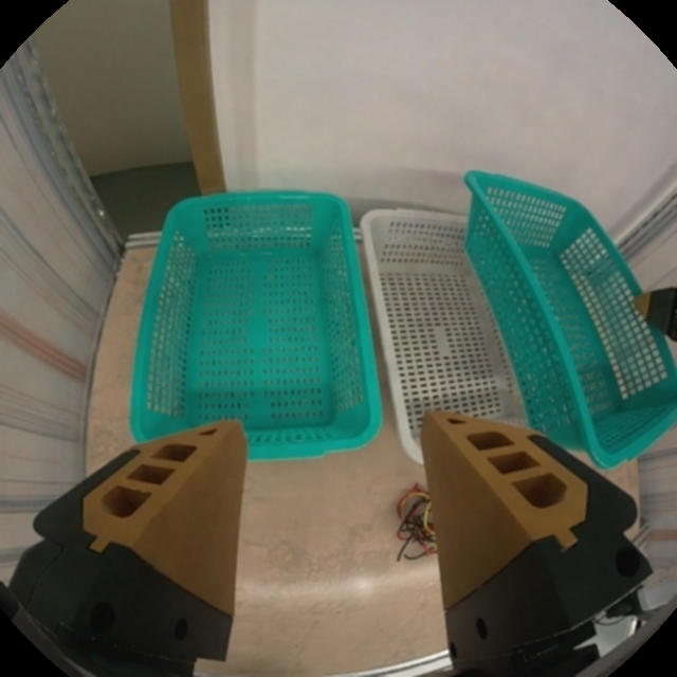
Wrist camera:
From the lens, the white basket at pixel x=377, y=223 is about 41.2 cm away.
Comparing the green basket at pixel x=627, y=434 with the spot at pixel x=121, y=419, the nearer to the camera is the green basket at pixel x=627, y=434.
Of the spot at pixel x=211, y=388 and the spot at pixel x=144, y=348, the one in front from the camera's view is the spot at pixel x=144, y=348.
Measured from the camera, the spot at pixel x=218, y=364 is 38.8 cm away.
